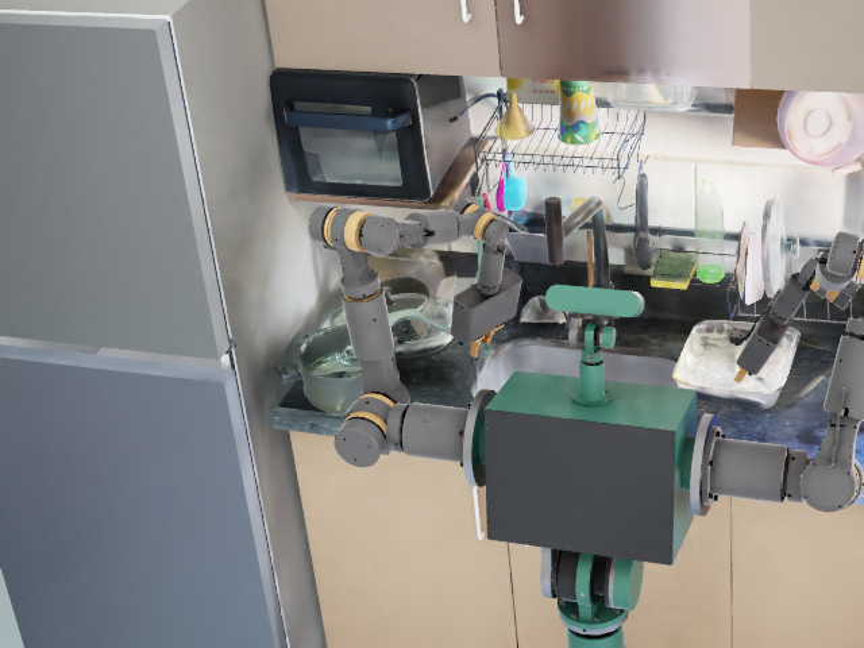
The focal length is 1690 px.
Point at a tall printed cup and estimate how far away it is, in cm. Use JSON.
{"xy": [585, 116], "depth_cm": 327.1}
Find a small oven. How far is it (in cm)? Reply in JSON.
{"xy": [394, 116], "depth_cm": 317.0}
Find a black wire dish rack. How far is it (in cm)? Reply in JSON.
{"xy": [500, 93], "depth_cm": 340.0}
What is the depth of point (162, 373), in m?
3.27
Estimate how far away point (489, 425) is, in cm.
277.0
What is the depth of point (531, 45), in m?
3.07
